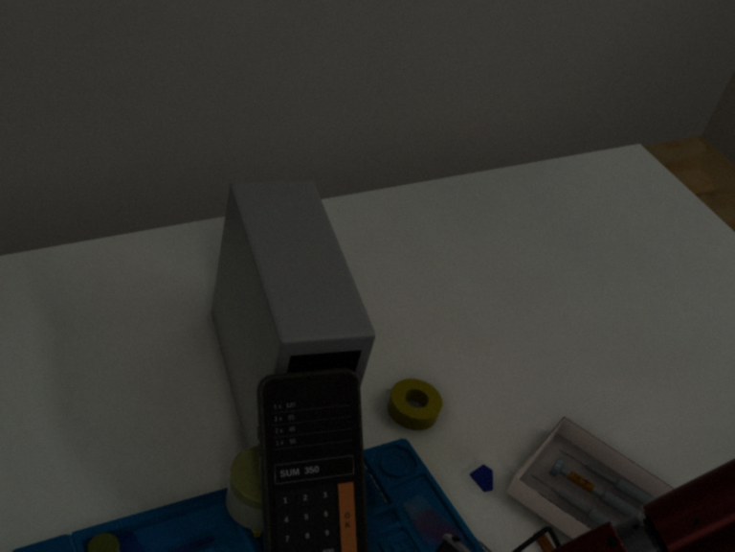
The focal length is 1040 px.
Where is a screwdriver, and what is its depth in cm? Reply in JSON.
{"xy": [621, 505], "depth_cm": 89.8}
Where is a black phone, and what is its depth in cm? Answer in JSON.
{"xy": [313, 413], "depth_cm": 78.1}
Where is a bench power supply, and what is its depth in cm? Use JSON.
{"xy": [270, 302], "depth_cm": 78.8}
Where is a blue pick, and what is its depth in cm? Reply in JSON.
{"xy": [486, 485], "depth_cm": 89.9}
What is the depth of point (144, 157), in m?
2.036
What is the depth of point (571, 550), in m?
0.507
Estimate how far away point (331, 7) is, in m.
2.010
